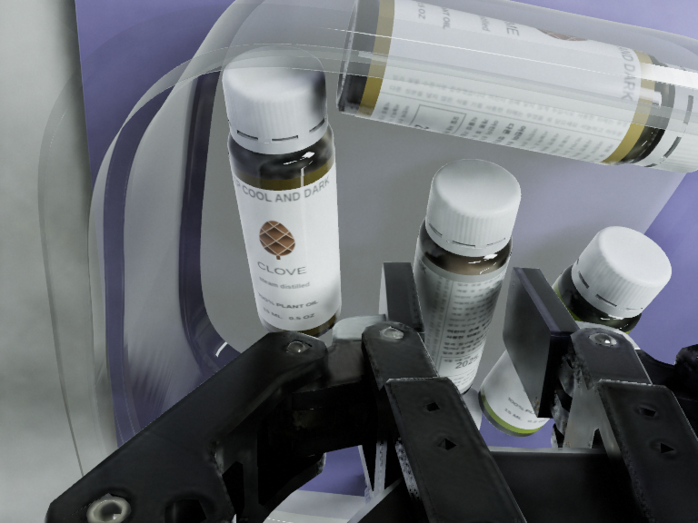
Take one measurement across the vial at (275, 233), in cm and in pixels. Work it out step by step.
True span ≈ 2.3 cm
Edge pixels: (243, 237), (337, 228)
Span in the image = sqrt((337 - 243)^2 + (237 - 228)^2) = 94 px
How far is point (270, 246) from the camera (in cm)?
15.6
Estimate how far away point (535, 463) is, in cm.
10.0
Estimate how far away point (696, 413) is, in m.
0.123
